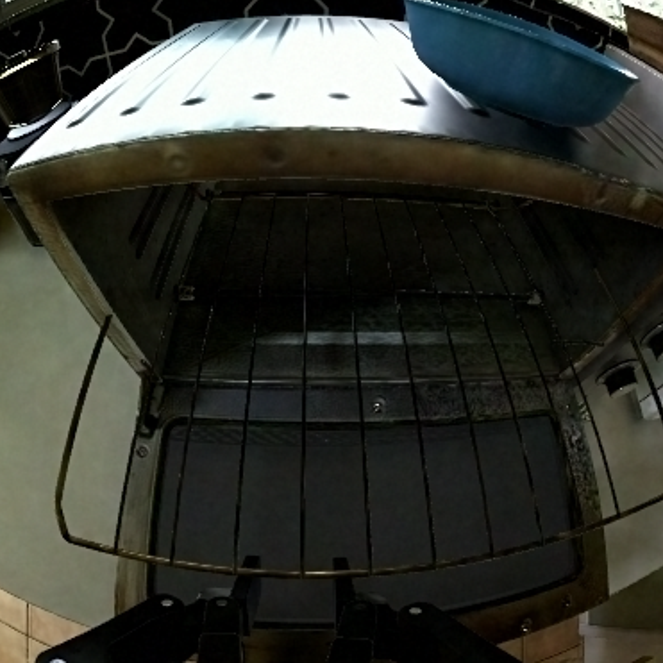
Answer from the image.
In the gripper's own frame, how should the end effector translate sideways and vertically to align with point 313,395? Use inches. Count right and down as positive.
(0.3, -3.1)

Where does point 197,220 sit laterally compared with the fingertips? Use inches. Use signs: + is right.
-4.2

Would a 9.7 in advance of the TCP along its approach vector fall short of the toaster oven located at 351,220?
no

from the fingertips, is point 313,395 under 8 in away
yes

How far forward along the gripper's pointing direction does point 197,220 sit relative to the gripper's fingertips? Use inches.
6.4

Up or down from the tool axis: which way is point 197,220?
up

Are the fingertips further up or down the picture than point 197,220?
down

